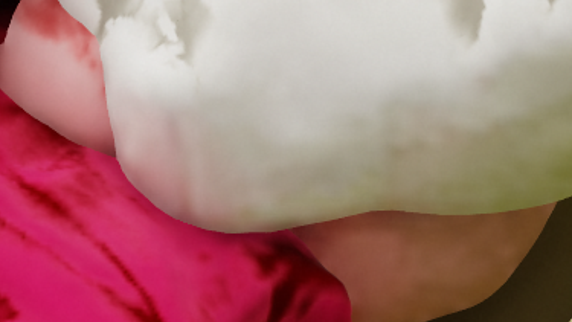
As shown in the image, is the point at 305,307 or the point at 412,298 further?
the point at 412,298

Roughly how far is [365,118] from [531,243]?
104 mm

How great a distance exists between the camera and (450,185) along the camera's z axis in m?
0.452

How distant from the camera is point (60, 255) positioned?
0.414m

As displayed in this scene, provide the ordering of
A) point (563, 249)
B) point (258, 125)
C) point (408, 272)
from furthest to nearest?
point (563, 249) > point (408, 272) > point (258, 125)

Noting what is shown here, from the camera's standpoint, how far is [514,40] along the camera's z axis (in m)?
0.426

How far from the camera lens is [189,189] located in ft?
1.407

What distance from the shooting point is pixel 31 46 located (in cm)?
44.0

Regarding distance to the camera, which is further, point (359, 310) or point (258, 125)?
point (359, 310)

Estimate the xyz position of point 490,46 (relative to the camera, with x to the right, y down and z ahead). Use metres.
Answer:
(0.044, -0.025, 0.427)

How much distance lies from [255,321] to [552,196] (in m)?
0.083

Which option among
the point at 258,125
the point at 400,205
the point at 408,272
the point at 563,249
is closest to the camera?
the point at 258,125

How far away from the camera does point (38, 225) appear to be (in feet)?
1.373

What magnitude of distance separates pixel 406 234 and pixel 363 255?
12mm

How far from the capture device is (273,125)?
0.432 metres

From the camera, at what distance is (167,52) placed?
1.387 feet

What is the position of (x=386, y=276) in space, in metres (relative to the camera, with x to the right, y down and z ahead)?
(0.025, 0.029, 0.492)

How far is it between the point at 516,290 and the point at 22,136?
0.166 metres

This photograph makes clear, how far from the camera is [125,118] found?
1.403 feet

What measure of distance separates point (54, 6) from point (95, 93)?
0.022 meters

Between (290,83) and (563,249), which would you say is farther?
(563,249)

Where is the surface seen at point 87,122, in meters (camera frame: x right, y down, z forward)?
(-0.044, -0.008, 0.439)

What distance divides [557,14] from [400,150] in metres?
0.047
